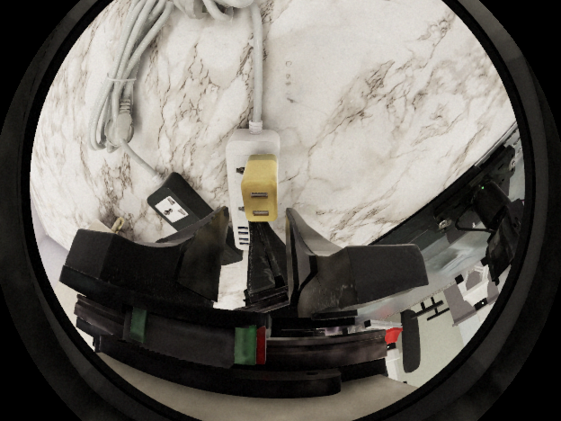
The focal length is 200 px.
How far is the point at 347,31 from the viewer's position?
117 mm

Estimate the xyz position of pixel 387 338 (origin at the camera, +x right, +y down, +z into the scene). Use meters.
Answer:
(0.546, 0.657, 0.771)

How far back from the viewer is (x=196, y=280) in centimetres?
8.6

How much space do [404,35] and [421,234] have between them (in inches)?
12.42

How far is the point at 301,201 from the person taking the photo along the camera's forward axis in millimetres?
251

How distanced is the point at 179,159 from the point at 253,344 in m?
0.226

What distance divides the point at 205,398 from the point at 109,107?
0.811 ft

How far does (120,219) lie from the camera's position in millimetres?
263

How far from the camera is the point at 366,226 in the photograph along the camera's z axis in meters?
0.284

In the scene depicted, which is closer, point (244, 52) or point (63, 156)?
point (244, 52)

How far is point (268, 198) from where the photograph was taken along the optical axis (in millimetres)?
146

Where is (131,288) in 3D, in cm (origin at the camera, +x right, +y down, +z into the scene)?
(-4.2, 2.2, 4.2)

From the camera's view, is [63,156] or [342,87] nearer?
[342,87]

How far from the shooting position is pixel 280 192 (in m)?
0.241

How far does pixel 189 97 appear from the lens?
0.158 meters

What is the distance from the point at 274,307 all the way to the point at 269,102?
18.1cm

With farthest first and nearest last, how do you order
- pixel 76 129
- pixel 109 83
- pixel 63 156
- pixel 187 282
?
pixel 63 156 → pixel 76 129 → pixel 109 83 → pixel 187 282
